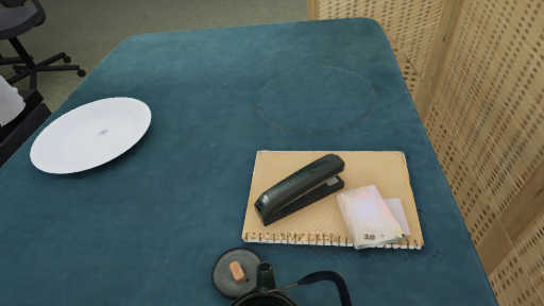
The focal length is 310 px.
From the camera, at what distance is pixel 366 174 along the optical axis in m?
0.430

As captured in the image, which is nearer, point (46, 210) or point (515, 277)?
point (46, 210)

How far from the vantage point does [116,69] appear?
764mm

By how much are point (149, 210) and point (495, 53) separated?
0.698 m

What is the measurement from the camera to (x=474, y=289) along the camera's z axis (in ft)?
1.048

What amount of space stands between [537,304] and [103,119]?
87.1 cm

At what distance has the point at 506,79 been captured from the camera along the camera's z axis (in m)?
0.602

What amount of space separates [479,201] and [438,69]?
0.354 meters

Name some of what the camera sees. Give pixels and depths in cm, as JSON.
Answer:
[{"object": "dark green kettle", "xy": [262, 294], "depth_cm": 27.0}, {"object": "black stapler", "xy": [267, 205], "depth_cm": 37.5}, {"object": "white round plate", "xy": [97, 145], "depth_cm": 55.5}]

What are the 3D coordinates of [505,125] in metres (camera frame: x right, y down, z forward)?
(0.460, -0.053, 0.620)

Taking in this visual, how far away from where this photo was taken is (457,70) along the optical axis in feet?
2.486

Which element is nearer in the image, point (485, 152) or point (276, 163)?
point (276, 163)

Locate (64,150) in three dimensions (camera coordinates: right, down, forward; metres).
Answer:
(-0.366, -0.005, 0.554)

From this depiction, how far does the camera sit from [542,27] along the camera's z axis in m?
0.510

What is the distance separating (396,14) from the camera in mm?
815

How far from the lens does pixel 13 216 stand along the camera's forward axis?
1.501 ft

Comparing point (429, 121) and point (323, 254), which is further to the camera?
point (429, 121)

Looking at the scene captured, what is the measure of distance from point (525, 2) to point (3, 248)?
2.908ft
